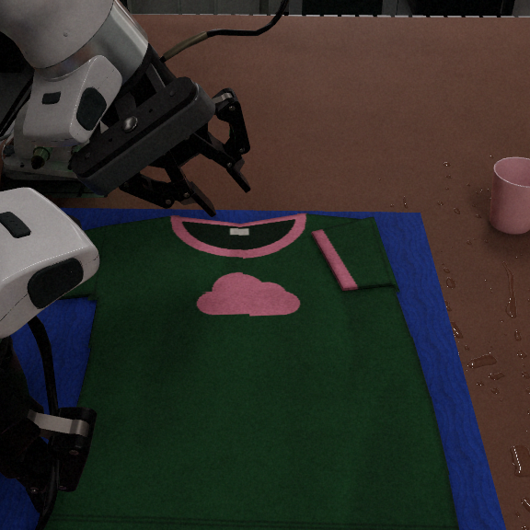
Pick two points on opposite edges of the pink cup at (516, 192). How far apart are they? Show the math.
Real size ≈ 10.7 cm
Endpoints: (503, 232), (528, 158)
Size in the image = √((528 - 503)² + (232 - 158)²) = 78 px
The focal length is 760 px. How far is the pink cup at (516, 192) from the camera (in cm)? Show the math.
Distance = focal length × real size / size in the image = 760 × 10.7 / 78 = 104.3 cm
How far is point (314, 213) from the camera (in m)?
0.893
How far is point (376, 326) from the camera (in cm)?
73.4
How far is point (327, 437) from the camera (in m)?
0.627
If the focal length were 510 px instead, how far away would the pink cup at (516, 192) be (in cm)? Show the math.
Distance = focal length × real size / size in the image = 510 × 10.7 / 78 = 70.0 cm
